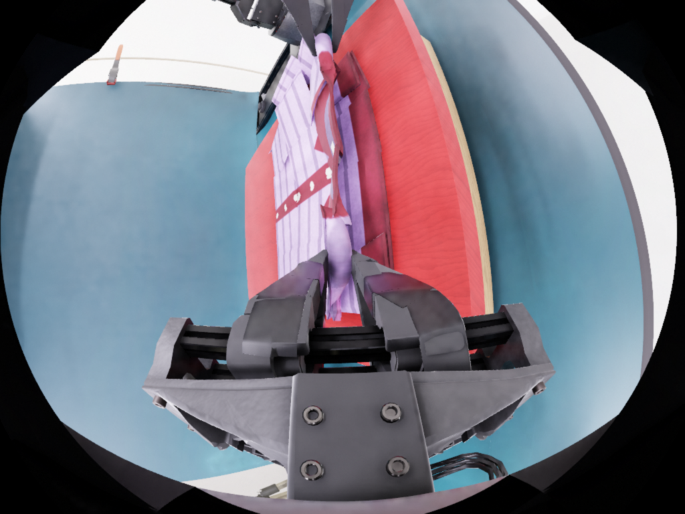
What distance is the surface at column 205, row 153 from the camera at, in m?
About 0.649 m.
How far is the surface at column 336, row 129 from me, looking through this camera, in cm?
Around 18.7 cm.
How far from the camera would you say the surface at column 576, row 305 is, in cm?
Approximately 13.8 cm.
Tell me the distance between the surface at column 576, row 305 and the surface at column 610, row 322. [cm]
Estimated: 3.2 cm.
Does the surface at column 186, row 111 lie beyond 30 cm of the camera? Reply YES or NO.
YES
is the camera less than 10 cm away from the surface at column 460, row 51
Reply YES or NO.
NO
